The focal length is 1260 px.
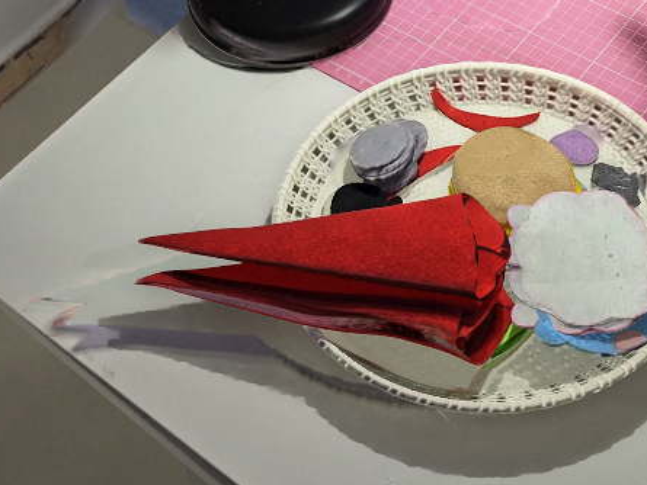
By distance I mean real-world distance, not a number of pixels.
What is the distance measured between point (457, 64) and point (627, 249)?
17.8 cm

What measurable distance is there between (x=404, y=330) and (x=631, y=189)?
0.620ft

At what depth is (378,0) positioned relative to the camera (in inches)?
34.80

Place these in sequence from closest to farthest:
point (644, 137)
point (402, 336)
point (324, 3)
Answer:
point (402, 336), point (644, 137), point (324, 3)

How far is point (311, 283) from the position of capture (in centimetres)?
73.2

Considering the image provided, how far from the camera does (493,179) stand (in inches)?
30.81

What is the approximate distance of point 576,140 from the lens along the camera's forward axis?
2.674 feet

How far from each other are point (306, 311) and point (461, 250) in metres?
0.096

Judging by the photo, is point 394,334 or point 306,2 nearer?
point 394,334

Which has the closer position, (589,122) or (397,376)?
(397,376)

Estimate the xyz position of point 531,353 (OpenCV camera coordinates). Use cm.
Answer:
(12.0, 6.4, 73.2)

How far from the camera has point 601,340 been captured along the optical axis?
0.712 metres

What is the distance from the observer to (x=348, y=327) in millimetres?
716

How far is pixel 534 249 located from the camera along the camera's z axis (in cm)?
74.7

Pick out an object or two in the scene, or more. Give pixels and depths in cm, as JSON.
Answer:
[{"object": "white felt cutout", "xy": [612, 272], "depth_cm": 73.4}]

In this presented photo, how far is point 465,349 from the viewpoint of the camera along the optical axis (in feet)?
2.315

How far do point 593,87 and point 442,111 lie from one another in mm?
99

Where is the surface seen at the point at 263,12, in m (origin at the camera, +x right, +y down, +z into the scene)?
(-0.041, -0.159, 0.871)
